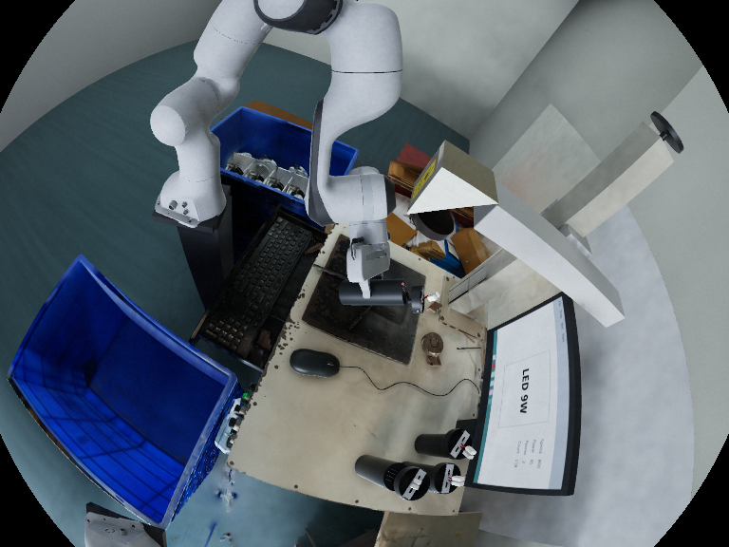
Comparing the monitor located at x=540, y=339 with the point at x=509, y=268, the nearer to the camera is the monitor located at x=540, y=339.
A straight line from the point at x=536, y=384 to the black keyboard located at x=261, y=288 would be 73.2 cm long.
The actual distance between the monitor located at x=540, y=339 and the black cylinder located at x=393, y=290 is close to 36.7 cm.
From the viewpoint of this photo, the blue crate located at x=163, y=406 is 74.0 cm away.
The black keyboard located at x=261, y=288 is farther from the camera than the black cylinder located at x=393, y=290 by 11.9 cm.
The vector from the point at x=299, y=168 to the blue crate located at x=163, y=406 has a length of 117.6 cm.
